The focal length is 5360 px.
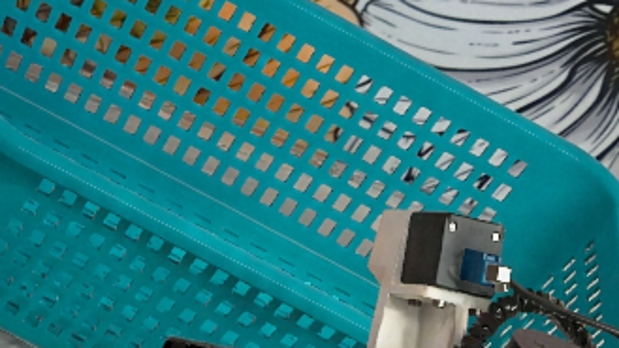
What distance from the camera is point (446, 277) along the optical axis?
2.09m

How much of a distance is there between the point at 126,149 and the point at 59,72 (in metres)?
0.05

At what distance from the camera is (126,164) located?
2475mm

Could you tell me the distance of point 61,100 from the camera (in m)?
2.46

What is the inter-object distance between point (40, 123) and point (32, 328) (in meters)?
0.19

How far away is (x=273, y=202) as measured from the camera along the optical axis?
249.4 centimetres

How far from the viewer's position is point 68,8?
8.039 ft

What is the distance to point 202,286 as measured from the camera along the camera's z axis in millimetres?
2264

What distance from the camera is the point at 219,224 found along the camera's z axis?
8.136 ft

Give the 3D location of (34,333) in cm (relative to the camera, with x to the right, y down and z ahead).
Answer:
(-11.8, 6.8, 229.3)

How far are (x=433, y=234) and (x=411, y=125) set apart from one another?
0.40 metres

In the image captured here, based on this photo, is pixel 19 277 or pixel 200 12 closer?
pixel 19 277

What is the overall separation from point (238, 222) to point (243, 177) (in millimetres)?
21

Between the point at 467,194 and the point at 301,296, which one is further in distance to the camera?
the point at 467,194

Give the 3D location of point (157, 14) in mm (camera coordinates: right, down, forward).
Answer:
(-70, -73, 2456)

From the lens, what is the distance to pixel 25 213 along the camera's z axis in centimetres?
224.8
